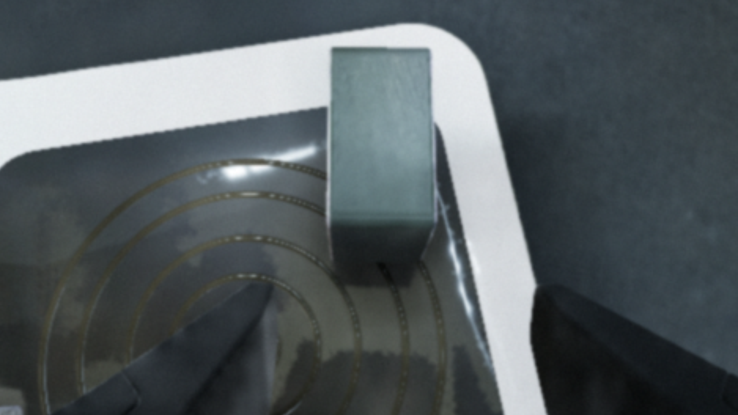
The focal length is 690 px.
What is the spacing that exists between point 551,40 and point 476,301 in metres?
0.10

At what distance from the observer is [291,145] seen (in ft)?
0.56

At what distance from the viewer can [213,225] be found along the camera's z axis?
0.540 ft

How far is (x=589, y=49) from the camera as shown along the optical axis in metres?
0.22

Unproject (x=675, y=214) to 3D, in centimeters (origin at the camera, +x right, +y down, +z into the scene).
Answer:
(9.0, 0.2, 20.4)

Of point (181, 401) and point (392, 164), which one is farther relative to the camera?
point (392, 164)

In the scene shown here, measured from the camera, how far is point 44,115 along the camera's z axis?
17.2cm

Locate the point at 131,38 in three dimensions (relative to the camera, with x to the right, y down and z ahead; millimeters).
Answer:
(-74, -53, 216)

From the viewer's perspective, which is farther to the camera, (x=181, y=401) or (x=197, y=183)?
(x=197, y=183)

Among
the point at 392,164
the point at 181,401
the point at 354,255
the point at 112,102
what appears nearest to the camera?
the point at 181,401

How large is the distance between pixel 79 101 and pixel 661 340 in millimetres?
146

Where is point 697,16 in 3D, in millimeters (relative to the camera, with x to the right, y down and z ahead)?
(106, -61, 222)

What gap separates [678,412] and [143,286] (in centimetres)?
12.4

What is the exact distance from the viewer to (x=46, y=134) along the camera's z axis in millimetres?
170

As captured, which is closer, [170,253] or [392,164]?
[392,164]

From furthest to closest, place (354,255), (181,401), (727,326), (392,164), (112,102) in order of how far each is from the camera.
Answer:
(727,326)
(112,102)
(354,255)
(392,164)
(181,401)

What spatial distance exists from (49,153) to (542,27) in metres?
0.15

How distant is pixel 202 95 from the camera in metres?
0.17

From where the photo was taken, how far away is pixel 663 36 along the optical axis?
0.22 m

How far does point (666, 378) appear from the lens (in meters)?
0.07

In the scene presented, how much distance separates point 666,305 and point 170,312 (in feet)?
0.44

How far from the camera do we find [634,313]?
19.6 cm

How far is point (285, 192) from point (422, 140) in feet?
0.16
